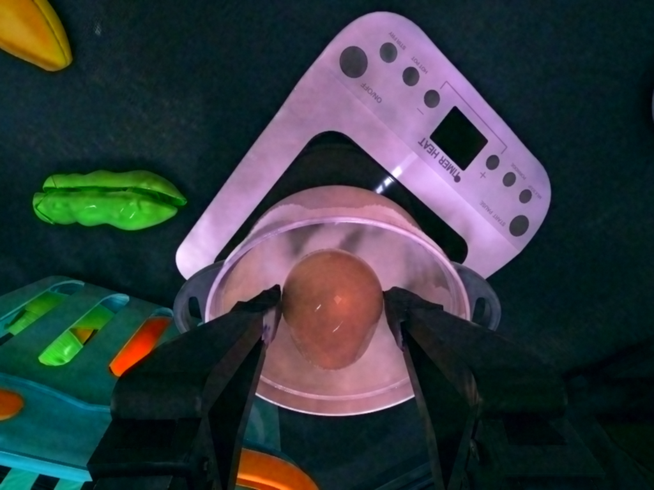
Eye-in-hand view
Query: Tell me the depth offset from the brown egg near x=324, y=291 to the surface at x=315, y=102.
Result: Close to 28mm.
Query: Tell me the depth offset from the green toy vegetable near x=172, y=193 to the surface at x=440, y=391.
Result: Close to -82mm.
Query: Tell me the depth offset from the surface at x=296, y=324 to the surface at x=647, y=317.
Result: Close to 128mm.
